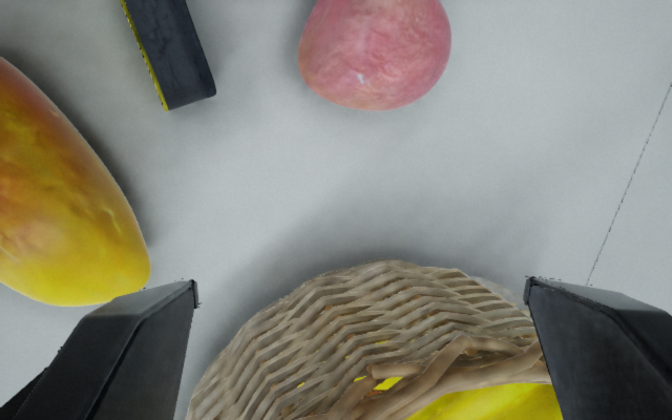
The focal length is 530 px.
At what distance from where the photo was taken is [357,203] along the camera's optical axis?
0.26 m

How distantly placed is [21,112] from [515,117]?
8.61 inches

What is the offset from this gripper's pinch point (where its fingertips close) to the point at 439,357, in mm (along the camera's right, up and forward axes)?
(29, -31, 67)

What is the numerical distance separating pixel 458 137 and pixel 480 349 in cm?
12.2

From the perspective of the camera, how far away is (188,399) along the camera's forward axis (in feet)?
0.82

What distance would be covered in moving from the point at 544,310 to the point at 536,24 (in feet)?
0.70

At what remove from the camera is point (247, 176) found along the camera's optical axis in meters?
0.24

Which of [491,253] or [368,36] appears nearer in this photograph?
[368,36]

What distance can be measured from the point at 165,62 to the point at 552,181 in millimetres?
209

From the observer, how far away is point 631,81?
29.2cm

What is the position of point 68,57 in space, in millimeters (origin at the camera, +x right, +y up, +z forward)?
(-102, 58, 204)

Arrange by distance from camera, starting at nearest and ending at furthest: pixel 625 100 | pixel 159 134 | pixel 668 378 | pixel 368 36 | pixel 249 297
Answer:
pixel 668 378
pixel 368 36
pixel 159 134
pixel 249 297
pixel 625 100

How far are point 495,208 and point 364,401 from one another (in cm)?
15.0

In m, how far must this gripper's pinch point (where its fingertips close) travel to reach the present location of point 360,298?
0.12

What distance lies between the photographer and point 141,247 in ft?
0.66

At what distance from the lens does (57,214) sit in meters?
0.17

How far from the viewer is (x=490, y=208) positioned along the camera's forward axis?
28.1cm

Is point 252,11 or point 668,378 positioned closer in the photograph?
point 668,378

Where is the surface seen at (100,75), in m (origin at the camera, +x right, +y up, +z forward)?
(-0.092, 0.053, 0.209)

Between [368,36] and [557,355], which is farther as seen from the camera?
[368,36]

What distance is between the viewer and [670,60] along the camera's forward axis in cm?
29.8

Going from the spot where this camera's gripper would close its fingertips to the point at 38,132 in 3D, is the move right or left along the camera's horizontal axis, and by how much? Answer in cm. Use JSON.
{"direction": "left", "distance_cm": 10.1}

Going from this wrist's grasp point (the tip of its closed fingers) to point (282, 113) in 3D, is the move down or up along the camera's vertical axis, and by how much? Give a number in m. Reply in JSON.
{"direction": "up", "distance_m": 0.058}

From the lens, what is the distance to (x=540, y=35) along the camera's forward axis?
268 millimetres

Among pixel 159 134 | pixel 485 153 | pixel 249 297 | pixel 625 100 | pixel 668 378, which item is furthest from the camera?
pixel 625 100

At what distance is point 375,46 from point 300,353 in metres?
0.11

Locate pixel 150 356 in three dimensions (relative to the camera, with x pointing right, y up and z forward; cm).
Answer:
(-2.5, -2.0, 7.2)
